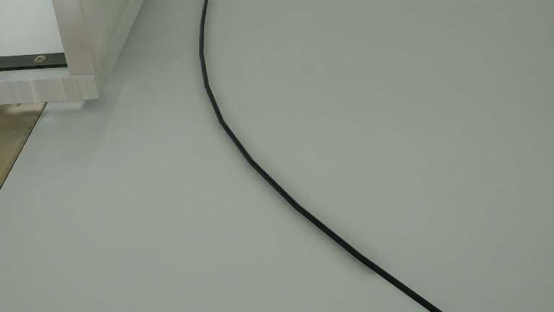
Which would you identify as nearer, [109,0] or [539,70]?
[539,70]

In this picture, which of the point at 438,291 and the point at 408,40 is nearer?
the point at 438,291

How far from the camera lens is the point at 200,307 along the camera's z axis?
18.55 inches

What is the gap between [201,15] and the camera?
0.76m

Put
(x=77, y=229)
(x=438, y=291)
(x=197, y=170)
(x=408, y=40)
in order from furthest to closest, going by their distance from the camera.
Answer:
(x=408, y=40), (x=197, y=170), (x=77, y=229), (x=438, y=291)

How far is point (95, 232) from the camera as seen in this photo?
1.749 feet

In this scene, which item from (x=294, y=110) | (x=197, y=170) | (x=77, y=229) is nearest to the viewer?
(x=77, y=229)

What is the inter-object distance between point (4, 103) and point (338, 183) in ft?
0.85

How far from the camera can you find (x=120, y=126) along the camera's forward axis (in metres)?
0.63

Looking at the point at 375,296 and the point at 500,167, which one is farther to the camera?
the point at 500,167

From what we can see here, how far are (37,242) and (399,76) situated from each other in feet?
0.86

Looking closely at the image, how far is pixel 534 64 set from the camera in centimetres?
64.3

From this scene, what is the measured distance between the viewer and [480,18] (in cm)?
71.0

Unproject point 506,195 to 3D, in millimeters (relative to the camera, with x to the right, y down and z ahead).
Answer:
(124, 21, 523)

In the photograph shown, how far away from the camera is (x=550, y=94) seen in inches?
23.91

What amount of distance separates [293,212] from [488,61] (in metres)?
0.20

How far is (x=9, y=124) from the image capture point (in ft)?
2.12

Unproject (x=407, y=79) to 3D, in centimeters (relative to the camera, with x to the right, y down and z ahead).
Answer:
(8.7, -5.0, 64.3)

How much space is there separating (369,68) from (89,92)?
0.19m

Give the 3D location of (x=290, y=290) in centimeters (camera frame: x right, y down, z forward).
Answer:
(0.7, 6.6, 47.5)

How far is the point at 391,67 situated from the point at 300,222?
0.592 ft

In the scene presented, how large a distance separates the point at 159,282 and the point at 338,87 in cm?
21.4

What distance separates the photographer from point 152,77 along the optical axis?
684 millimetres
